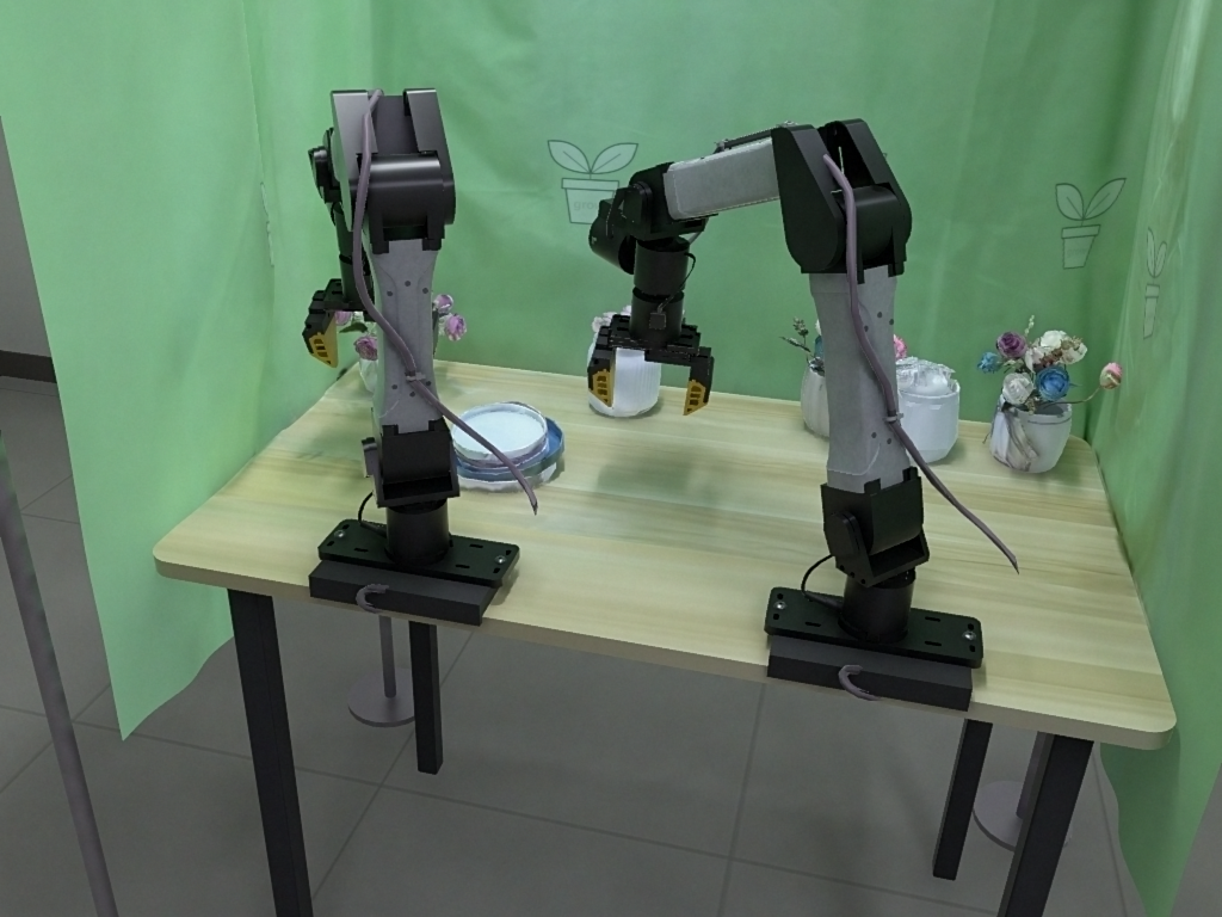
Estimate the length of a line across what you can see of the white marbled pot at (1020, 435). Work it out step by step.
Actual size ~ 15.0 cm
Edges: (985, 353), (1071, 424)
Size in pixels = sqrt((1071 - 985)**2 + (424 - 353)**2) = 112 px
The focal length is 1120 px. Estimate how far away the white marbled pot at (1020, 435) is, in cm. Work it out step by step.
Depth = focal length * actual size / size in pixels = 1120 * 15.0 / 112 = 150.0 cm
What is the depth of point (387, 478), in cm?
109.1
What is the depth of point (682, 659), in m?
1.06
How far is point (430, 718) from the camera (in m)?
1.87
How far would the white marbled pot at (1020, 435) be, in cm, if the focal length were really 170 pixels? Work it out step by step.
Depth = focal length * actual size / size in pixels = 170 * 15.0 / 112 = 22.8 cm
